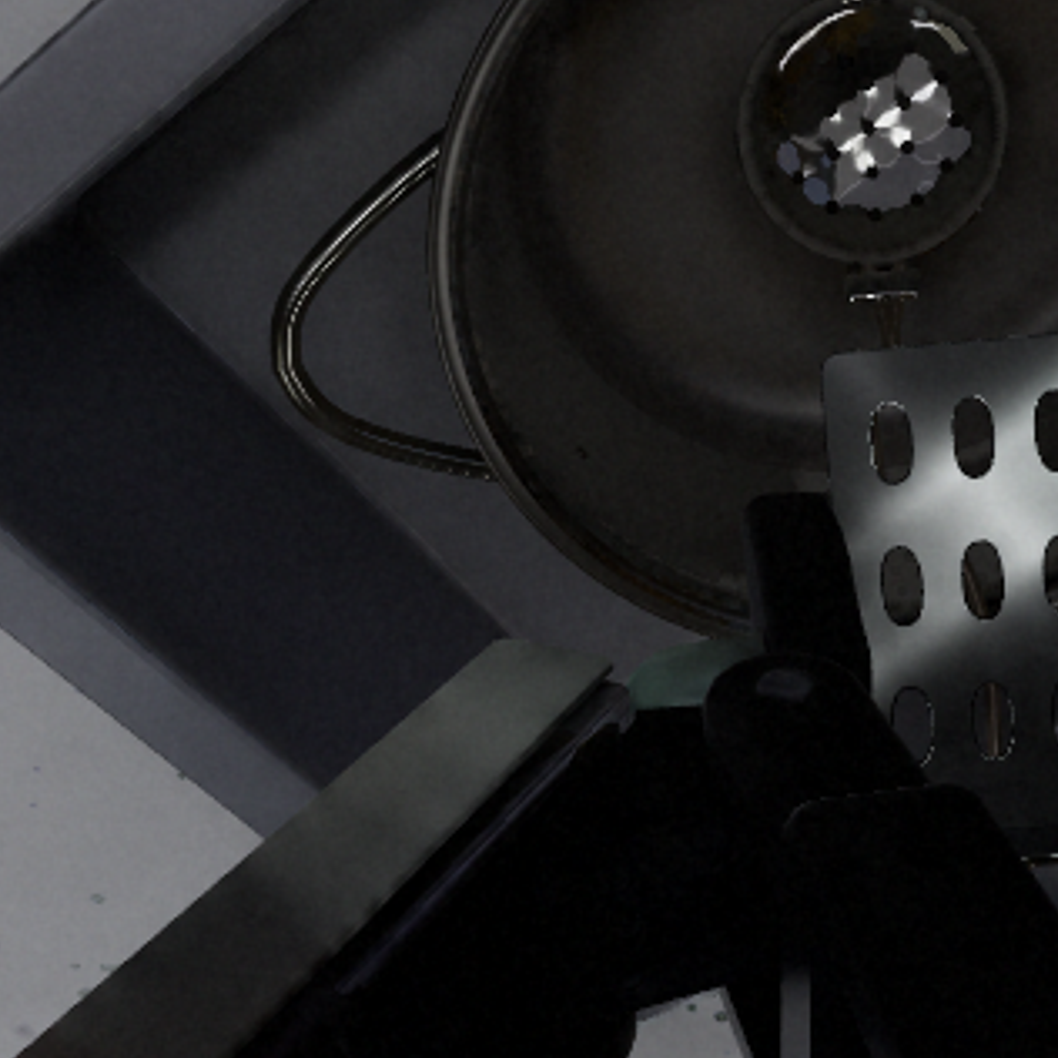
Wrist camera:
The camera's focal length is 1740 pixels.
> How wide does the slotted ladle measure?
4.4 centimeters.
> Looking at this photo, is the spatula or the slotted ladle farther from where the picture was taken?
The slotted ladle.
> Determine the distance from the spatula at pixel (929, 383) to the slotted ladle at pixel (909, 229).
13.3 centimeters.
